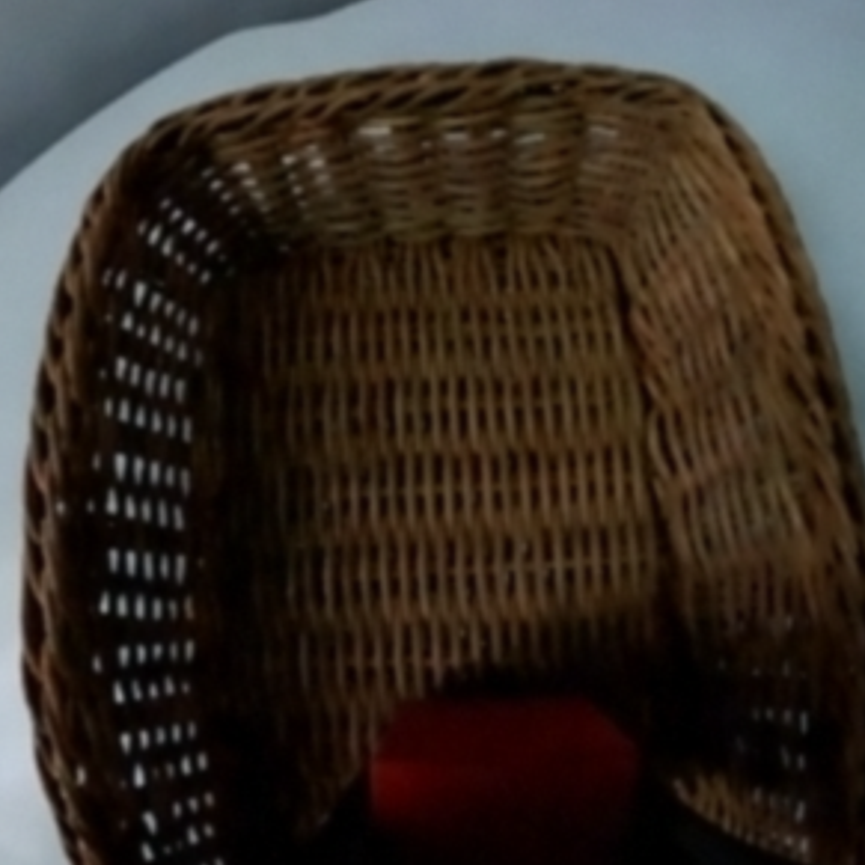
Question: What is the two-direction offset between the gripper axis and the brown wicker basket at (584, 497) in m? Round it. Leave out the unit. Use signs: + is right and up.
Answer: [0.03, 0.06]

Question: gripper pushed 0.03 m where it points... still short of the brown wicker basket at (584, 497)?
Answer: Yes

